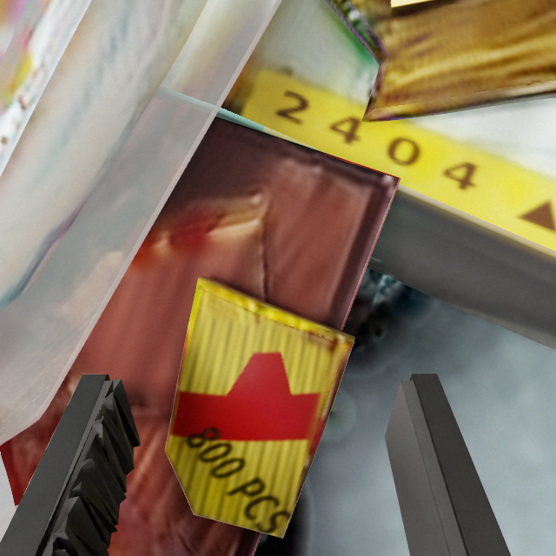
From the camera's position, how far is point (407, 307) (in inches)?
29.77

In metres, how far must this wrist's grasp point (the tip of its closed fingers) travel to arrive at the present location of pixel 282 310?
0.05

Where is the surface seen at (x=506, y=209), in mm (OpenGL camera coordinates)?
(83, 25, -155)

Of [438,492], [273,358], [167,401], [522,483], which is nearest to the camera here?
[438,492]

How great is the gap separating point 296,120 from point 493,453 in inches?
30.21

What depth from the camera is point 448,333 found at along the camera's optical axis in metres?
0.75

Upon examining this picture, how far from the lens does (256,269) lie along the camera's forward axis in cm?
16.3

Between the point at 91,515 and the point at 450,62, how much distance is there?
172 millimetres

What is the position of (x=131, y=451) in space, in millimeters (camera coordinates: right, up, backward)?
(-41, -49, -120)

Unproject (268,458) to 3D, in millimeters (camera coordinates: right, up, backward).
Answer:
(-3, -64, -150)

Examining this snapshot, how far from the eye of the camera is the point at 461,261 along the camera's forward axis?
0.25m

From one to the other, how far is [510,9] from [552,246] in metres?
0.08

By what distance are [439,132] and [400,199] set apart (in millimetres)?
29

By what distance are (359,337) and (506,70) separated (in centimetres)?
65.1

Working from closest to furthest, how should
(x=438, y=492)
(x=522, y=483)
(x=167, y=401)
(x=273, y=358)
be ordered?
(x=438, y=492) → (x=273, y=358) → (x=167, y=401) → (x=522, y=483)

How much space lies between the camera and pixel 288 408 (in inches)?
5.86

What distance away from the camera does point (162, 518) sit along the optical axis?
169mm

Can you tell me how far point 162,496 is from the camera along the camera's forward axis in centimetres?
16.9

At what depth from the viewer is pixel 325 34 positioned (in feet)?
0.54

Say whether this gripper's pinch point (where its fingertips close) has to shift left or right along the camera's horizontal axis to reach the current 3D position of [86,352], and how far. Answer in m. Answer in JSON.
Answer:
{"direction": "left", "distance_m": 0.074}

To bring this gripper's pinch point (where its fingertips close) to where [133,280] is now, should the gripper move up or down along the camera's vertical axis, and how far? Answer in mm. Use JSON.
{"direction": "up", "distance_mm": 35}

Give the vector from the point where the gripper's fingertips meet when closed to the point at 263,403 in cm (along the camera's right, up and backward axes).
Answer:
(0.0, -0.8, -3.1)

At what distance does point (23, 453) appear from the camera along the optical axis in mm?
178

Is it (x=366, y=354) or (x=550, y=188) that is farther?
(x=366, y=354)

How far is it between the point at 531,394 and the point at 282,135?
749mm

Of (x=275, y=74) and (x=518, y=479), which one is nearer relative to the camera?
(x=275, y=74)
